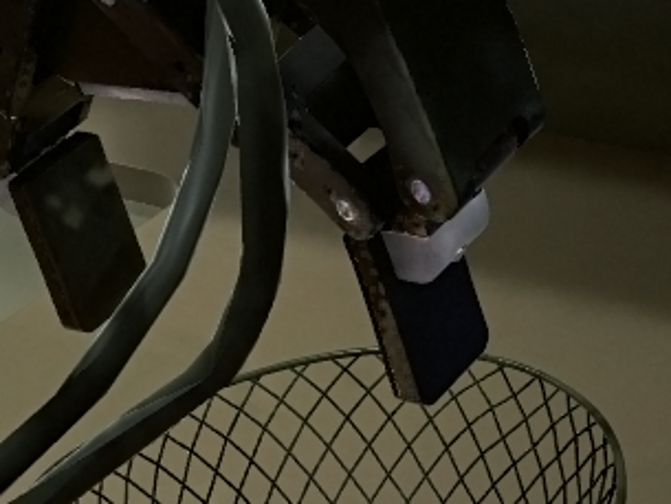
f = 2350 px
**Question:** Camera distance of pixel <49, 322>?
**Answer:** 103.6 centimetres

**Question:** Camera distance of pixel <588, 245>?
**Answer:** 107.4 centimetres

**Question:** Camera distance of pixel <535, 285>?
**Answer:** 104.3 centimetres

